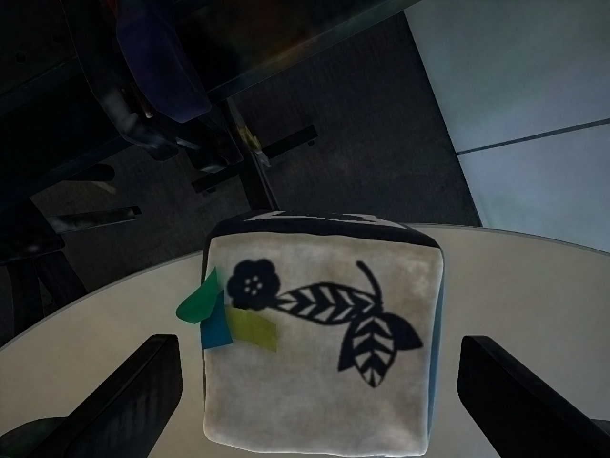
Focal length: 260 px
Let me know whether the surface at column 271, row 342 is farther from the camera than 13 cm.
No.
Identify the one closer to the camera: the surface at column 56, row 110 or the surface at column 247, row 230.
The surface at column 247, row 230.
ok so the surface at column 249, row 330 and the surface at column 519, row 267, which one is further away from the camera in this shot
The surface at column 519, row 267.
